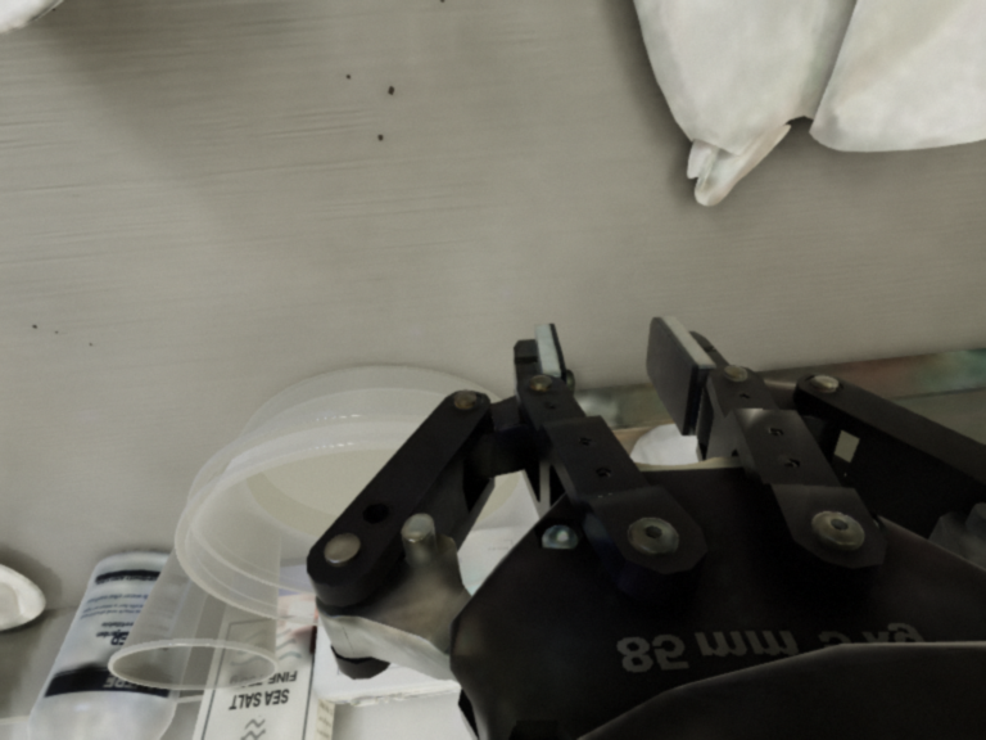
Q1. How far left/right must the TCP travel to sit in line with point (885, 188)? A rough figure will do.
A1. 18 centimeters right

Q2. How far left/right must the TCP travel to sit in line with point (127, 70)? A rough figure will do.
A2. 18 centimeters left

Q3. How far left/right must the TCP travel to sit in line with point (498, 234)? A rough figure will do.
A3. 3 centimeters left

